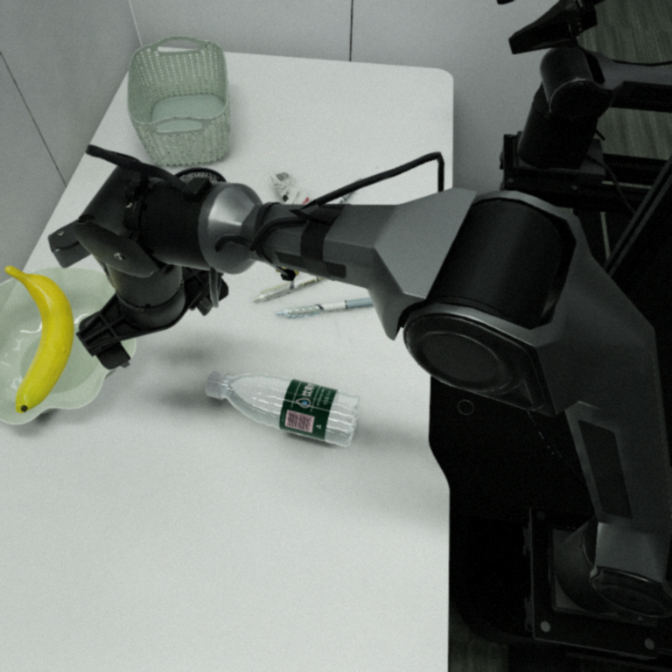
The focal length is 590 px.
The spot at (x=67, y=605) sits 583 mm from the camera.
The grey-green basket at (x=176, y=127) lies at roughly 984 mm from the camera.
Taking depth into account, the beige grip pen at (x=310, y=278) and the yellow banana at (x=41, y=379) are 352 mm apart.
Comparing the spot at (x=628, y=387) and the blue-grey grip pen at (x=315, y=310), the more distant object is the blue-grey grip pen at (x=315, y=310).
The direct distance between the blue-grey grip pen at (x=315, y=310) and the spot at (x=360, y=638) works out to 389 mm.
